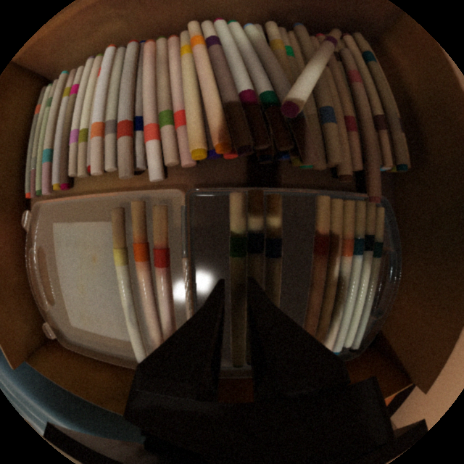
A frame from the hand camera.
> How much must you move, and which ways, to put your fingers on the point at x=190, y=167?
A: 2.9 centimeters left, then 6.2 centimeters up, then 4.0 centimeters forward B: 2.9 centimeters left, then 6.2 centimeters down, then 4.0 centimeters forward C: 2.9 centimeters right, then 6.2 centimeters down, then 4.0 centimeters forward D: 2.9 centimeters right, then 6.2 centimeters up, then 4.0 centimeters forward
A
> Which way should you move, and how far in each direction, so you point directly at the point at x=166, y=54?
A: 5.4 centimeters right, then 15.6 centimeters up B: 5.4 centimeters left, then 15.6 centimeters down C: 5.4 centimeters left, then 15.6 centimeters up D: 5.4 centimeters right, then 15.6 centimeters down
C
> How far must the arm move sideways so the gripper is aligned with the point at x=345, y=240?
A: 7.3 centimeters right B: 7.3 centimeters left
A
> Estimate how much forward motion is left before the fingertips draw level with the point at x=166, y=54.
A: 36.9 centimeters B: 7.1 centimeters C: 12.3 centimeters D: 21.3 centimeters
B
